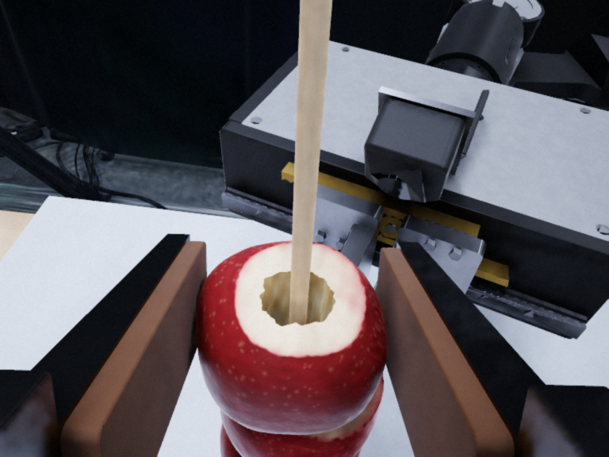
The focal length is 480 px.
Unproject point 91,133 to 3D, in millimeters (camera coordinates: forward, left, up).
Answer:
(1322, 588, 262)

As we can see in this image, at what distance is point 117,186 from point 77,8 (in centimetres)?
45.8

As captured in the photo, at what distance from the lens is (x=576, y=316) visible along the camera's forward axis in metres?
0.159

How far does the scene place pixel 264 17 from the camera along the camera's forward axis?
111.5cm

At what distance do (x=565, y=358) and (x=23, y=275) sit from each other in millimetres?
382

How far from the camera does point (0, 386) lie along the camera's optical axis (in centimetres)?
3.3

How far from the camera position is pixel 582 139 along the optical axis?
0.587 ft

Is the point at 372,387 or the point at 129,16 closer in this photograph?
the point at 372,387

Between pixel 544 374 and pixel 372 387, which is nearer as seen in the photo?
pixel 372 387

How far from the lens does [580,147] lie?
0.175 meters

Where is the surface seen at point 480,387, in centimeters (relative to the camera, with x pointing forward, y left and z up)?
(4.4, -1.6, -1.5)

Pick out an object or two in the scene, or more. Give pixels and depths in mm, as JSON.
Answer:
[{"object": "pale wooden skewer", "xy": [308, 112], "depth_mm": 46}, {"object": "red cored fruit", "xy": [323, 372], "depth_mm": 63}]

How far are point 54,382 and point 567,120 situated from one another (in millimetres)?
199

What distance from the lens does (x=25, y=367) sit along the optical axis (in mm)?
295

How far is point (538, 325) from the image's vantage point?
0.172 meters

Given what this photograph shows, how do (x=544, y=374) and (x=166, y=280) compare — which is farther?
(x=544, y=374)

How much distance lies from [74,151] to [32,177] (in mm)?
147

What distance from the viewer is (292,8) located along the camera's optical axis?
1.108 m
